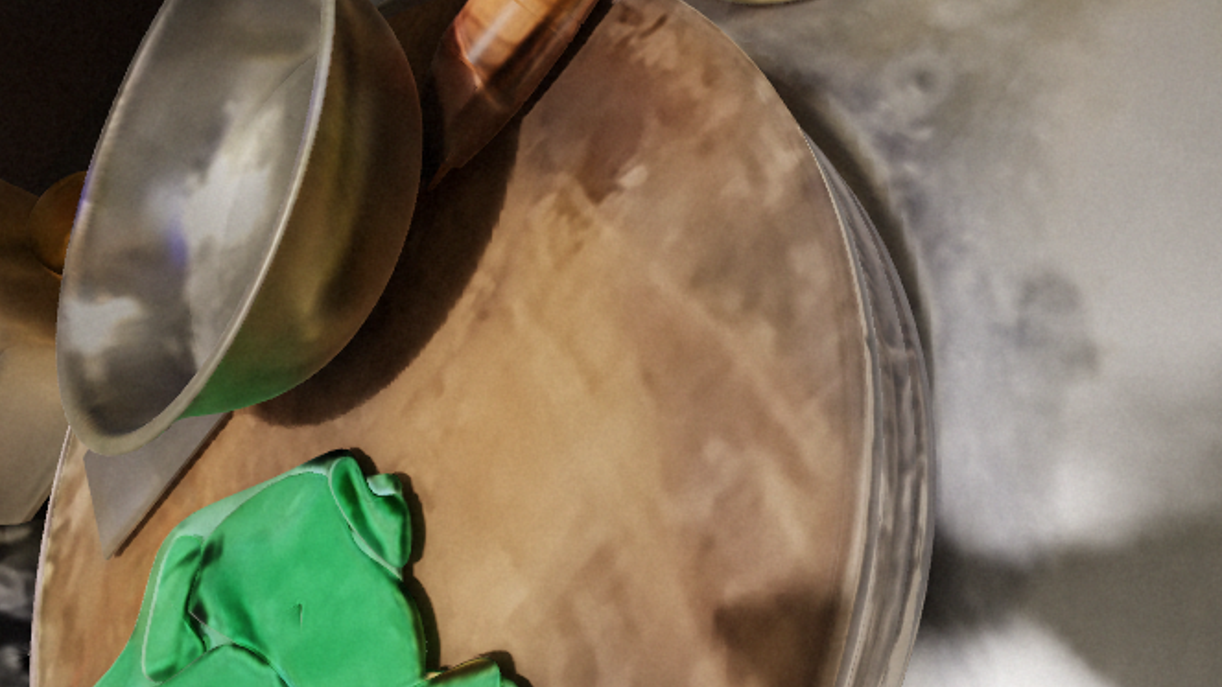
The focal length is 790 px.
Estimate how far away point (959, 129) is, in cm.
30.3
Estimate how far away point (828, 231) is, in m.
0.221
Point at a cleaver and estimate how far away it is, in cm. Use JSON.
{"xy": [526, 45], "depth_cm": 28.1}
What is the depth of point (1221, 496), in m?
0.230
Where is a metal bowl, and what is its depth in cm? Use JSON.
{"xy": [198, 255], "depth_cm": 34.8}
